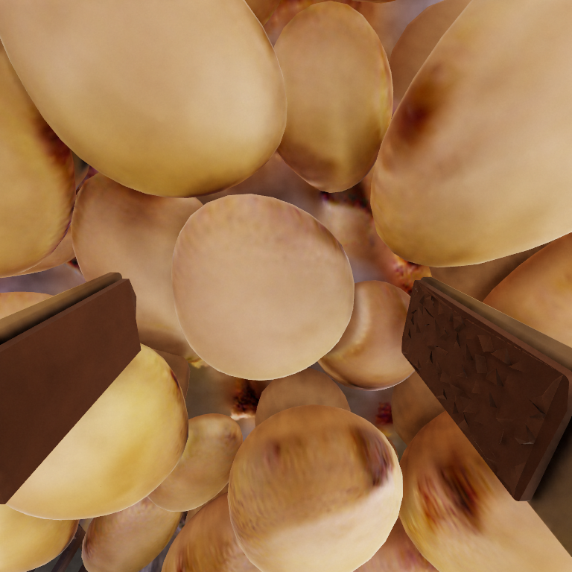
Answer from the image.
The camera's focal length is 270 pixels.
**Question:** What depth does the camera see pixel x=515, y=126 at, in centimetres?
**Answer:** Its depth is about 4.6cm.

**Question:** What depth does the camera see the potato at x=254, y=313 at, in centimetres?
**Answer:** Its depth is about 7.5cm.

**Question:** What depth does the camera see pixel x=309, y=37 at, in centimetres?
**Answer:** Its depth is about 8.2cm.

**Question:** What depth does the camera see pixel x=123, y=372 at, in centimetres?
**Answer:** Its depth is about 9.7cm.

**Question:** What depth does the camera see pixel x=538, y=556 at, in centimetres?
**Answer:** Its depth is about 8.5cm.

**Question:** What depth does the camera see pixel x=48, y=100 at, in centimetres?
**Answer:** Its depth is about 6.5cm.

